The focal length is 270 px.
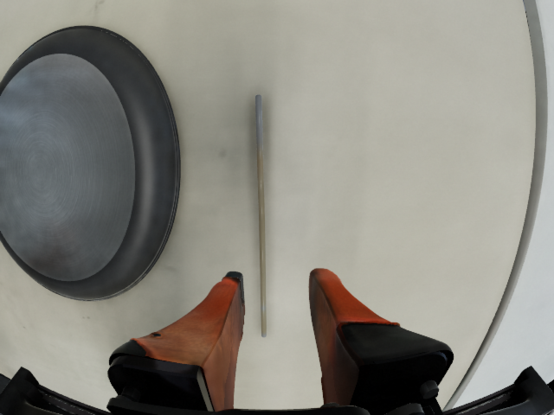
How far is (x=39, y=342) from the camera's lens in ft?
0.757

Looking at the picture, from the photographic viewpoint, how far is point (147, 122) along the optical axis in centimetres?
16.9

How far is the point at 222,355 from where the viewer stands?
69 millimetres

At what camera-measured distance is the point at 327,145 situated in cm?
19.4

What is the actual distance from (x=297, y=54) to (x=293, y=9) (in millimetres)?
38

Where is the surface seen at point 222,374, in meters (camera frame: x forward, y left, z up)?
(0.066, 0.015, -0.047)

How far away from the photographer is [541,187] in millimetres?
196

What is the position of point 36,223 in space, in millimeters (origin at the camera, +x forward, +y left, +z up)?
(178, 215, -14)

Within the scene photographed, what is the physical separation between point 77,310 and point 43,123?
188mm

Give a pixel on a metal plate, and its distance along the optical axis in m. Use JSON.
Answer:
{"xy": [67, 239], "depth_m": 0.183}

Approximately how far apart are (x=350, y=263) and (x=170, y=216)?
0.484 ft

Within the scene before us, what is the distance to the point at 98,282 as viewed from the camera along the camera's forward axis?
0.194m

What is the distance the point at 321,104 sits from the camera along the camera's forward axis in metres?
0.187

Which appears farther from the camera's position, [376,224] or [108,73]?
[376,224]

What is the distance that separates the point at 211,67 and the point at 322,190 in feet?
0.404

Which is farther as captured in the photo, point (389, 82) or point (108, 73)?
point (389, 82)

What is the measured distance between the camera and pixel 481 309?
0.801 ft

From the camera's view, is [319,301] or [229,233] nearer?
[319,301]
